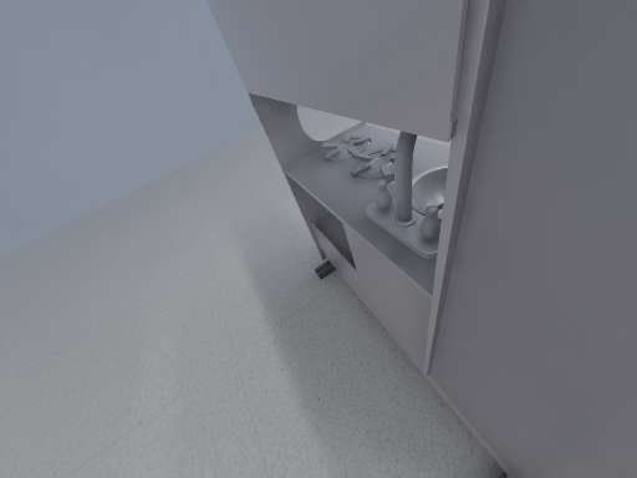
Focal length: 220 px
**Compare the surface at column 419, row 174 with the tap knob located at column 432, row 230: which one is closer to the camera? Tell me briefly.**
Pretty sure it's the tap knob located at column 432, row 230.

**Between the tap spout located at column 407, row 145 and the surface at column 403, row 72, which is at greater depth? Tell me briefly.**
It's the tap spout located at column 407, row 145.

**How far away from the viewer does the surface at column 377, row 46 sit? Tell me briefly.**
The depth is 15.0 cm.

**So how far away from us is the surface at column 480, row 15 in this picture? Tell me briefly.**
Depth: 10.1 cm.

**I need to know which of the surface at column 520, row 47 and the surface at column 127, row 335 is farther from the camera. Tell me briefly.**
I'd go with the surface at column 127, row 335.

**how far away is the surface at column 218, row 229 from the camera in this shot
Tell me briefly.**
145.5 cm.

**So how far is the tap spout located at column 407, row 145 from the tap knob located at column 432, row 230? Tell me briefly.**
Around 12.0 cm, point to point.

